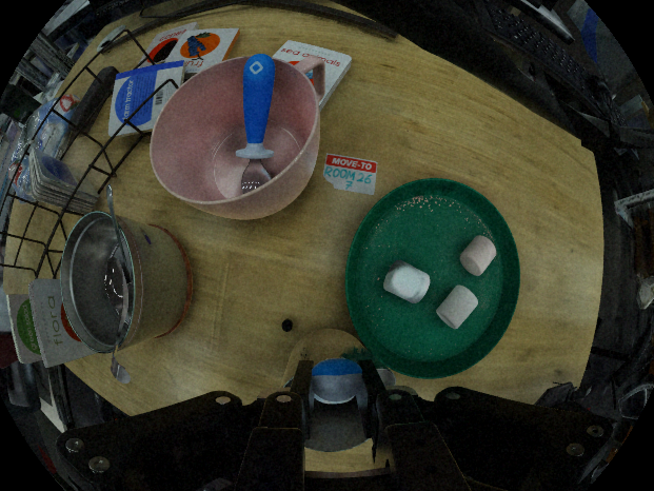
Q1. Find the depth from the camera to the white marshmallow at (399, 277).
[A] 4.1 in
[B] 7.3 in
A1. B

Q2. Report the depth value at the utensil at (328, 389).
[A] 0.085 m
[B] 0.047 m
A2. A

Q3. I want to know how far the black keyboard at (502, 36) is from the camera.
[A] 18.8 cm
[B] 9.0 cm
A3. A

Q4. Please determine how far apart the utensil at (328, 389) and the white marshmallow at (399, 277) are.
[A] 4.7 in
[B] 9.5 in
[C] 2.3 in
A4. A

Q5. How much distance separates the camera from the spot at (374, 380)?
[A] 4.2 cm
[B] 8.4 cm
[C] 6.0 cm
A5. B

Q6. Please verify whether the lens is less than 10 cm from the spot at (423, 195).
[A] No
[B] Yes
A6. A

